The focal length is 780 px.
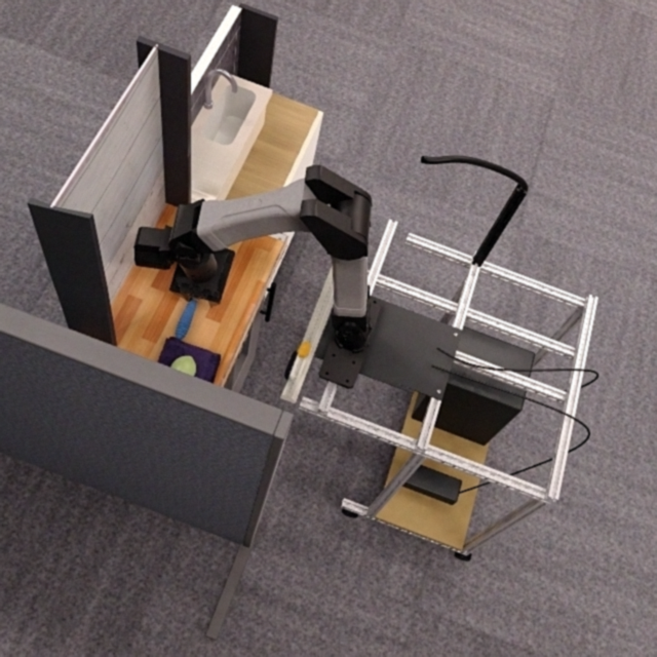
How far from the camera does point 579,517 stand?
6.743ft

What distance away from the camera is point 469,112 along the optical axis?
264.4cm

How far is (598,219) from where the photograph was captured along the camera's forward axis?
2.52 meters

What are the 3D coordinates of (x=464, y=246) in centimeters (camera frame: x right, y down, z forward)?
(41.7, -25.0, 239.0)

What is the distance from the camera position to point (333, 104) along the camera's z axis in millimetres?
2567

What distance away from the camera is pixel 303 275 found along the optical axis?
7.405 ft

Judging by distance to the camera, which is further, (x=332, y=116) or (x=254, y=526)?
(x=332, y=116)

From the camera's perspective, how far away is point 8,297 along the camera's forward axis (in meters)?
2.09

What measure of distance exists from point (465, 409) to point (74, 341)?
3.297ft

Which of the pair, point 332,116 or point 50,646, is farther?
point 332,116

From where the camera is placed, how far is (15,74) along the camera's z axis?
2423mm

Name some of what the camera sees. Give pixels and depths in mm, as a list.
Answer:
- blue handled spoon [185,319]: 1454 mm

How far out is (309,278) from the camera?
7.401ft

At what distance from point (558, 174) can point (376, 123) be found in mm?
627

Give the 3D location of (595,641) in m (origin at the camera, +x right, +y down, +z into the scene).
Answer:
(0.658, 0.769, 1.919)

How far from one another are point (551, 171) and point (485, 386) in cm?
109.1

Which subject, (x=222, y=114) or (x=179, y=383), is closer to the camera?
(x=179, y=383)

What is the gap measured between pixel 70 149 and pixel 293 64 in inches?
31.33
